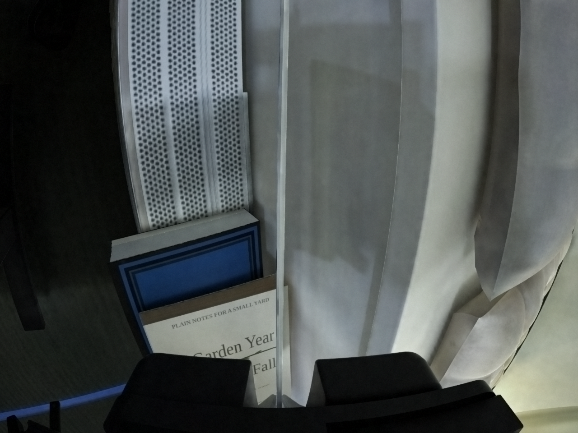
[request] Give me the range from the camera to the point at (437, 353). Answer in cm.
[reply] 21.9 cm.
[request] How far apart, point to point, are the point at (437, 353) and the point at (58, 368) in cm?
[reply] 112.6 cm.
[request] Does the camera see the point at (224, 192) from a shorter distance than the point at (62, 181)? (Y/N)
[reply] Y.
